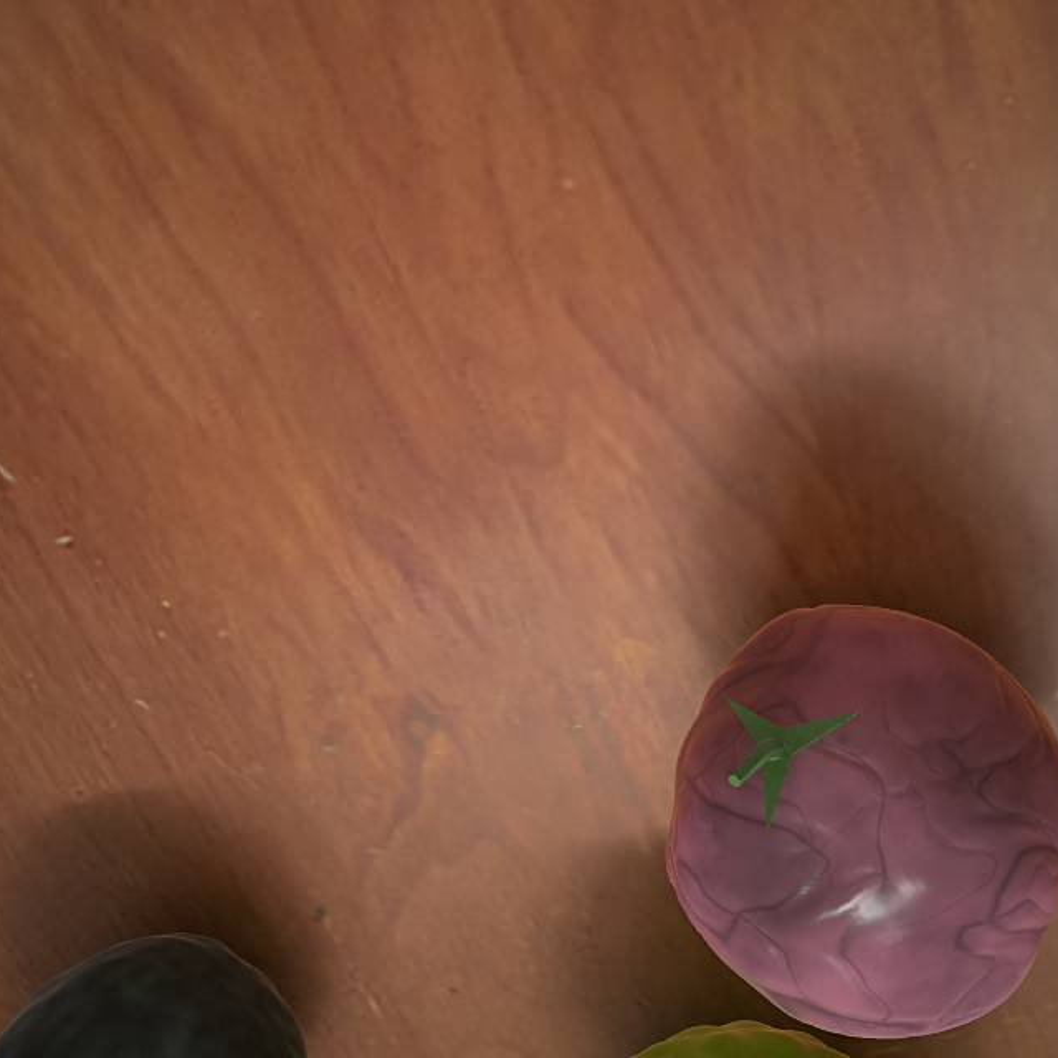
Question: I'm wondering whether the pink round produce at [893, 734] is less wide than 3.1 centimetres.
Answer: no

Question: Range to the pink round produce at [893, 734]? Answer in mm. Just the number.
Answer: 193

